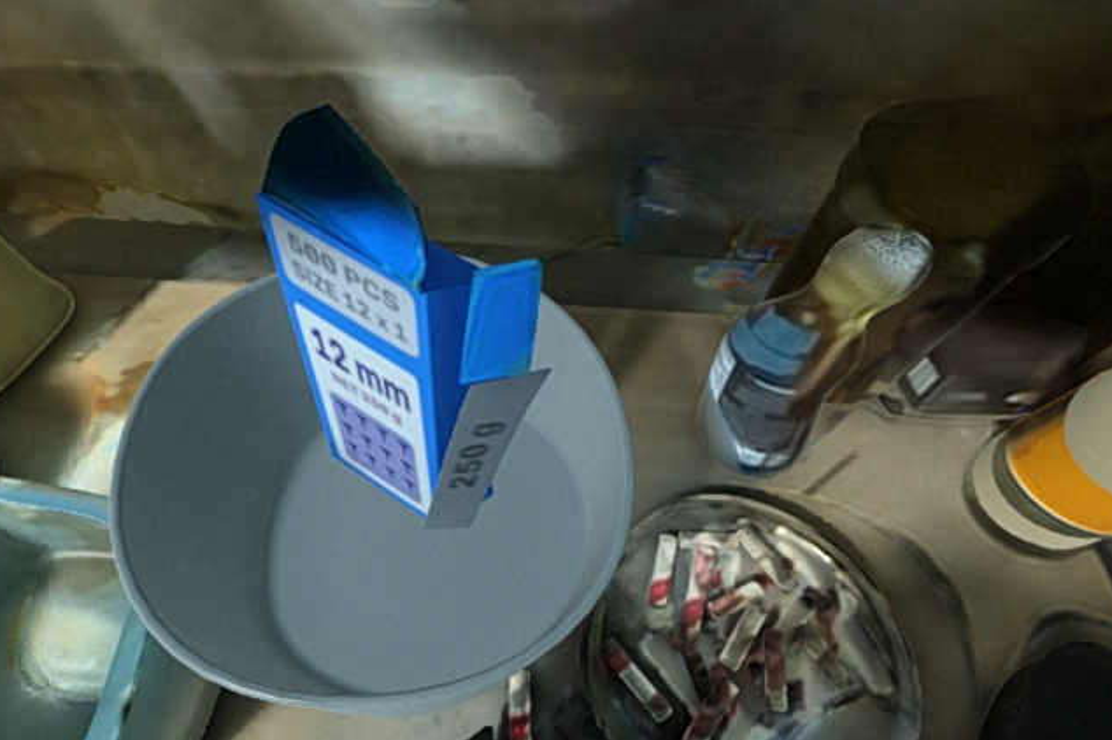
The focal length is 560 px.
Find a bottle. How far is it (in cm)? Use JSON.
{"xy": [819, 330], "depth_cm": 18.6}
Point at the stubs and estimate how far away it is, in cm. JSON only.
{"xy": [723, 695], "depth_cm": 19.6}
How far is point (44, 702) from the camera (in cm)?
18.8
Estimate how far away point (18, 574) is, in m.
0.207
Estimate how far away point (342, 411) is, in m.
0.198
